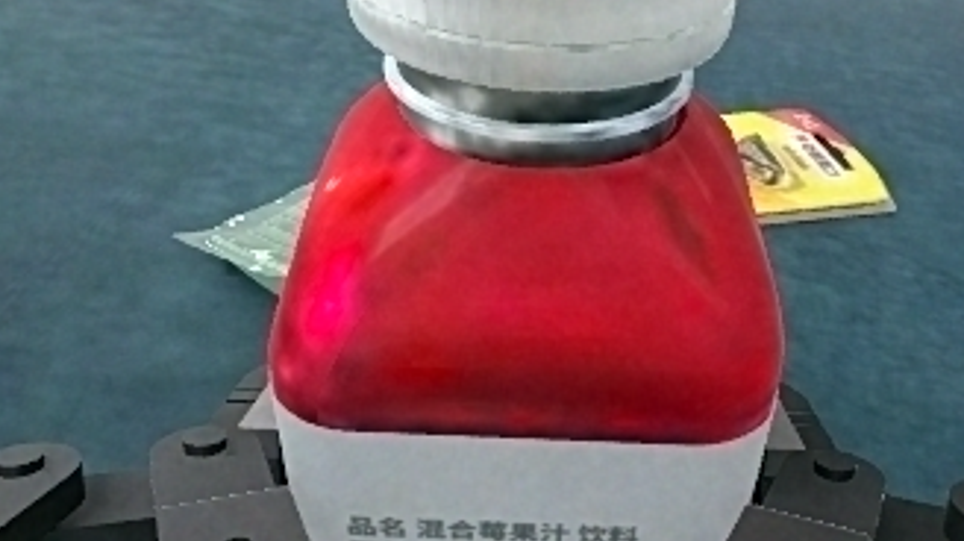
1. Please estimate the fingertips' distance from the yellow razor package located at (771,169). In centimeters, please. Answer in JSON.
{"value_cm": 31}
